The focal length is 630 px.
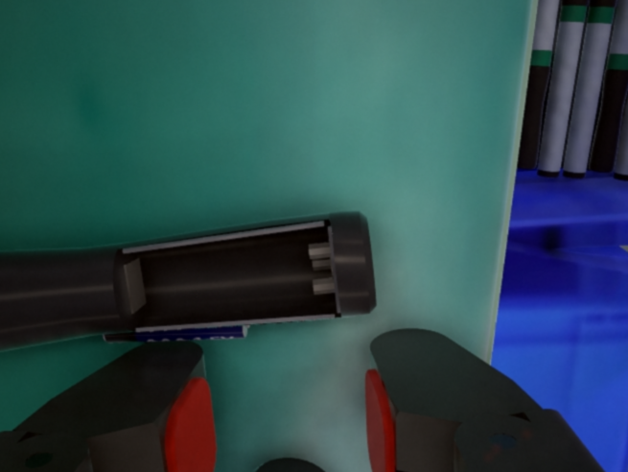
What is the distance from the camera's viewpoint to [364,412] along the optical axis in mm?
211

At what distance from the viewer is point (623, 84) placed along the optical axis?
2.480 feet

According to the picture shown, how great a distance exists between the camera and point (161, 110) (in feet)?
0.60

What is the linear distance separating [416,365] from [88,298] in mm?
92

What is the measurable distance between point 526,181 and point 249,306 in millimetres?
741

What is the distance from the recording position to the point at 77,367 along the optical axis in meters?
0.21

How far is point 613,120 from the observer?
769 mm

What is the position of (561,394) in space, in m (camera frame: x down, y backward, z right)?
(0.170, -0.670, 0.265)

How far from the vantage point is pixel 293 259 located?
0.633ft

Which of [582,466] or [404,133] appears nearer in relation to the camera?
[582,466]

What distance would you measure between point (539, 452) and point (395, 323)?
73 millimetres

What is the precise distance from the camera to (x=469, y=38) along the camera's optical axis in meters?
0.18

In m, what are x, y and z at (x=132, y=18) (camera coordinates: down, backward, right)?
(-0.060, -0.177, -0.050)

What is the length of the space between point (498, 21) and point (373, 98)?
0.04 m

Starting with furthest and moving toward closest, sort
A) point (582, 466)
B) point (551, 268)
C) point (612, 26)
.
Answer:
1. point (612, 26)
2. point (551, 268)
3. point (582, 466)

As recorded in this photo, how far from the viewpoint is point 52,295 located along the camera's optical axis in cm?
17.2

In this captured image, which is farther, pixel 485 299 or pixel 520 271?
pixel 520 271

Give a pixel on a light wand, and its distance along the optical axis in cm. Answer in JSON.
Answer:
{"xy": [124, 289], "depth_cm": 17.8}
